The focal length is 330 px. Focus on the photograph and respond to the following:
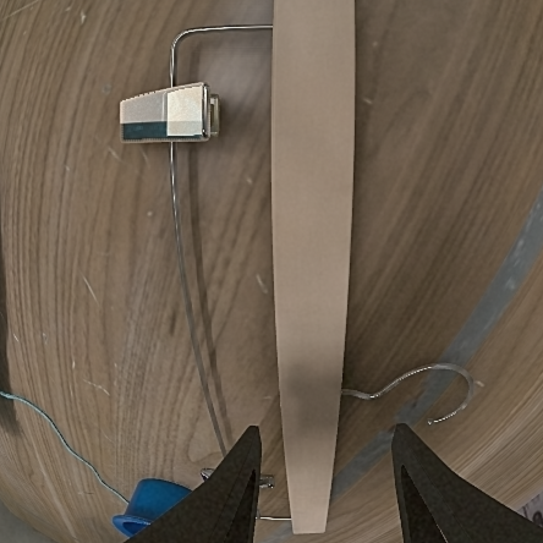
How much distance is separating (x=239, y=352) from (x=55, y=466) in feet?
0.965

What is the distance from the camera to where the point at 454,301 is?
13.1 cm

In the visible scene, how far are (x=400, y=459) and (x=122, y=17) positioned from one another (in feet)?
0.638

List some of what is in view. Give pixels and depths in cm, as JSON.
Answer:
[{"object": "hanger", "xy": [312, 388], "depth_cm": 13.8}]

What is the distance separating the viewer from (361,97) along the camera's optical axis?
0.102 m

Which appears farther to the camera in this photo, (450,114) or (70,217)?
(70,217)

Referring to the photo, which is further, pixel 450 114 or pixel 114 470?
pixel 114 470

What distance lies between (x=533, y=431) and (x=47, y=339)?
34.0 centimetres

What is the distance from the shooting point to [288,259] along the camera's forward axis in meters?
0.114

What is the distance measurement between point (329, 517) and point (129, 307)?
0.238 metres

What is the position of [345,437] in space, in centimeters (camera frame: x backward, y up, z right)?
(-17.4, -9.9, 4.0)

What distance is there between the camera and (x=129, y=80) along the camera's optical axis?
0.107 metres

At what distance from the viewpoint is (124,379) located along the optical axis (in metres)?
0.173

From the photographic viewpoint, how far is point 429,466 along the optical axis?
0.071 metres

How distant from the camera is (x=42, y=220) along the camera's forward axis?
0.138 metres

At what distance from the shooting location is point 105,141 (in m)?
0.119

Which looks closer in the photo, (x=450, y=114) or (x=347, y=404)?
(x=450, y=114)

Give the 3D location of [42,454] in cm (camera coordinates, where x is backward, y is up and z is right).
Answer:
(-24.9, -19.4, -24.2)
